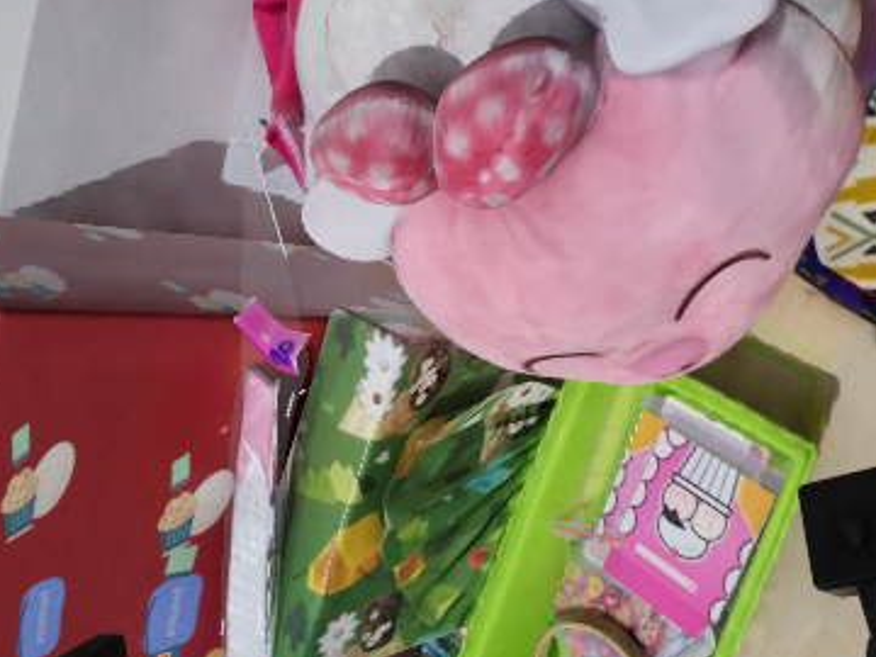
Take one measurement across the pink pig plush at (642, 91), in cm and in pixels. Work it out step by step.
Real size ≈ 28.5 cm
Endpoints: (272, 91), (860, 91)
Size in the image = 860 - 272 = 588 px
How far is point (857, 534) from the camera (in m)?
0.376
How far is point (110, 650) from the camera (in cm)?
11.6
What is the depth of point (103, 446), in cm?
46.2
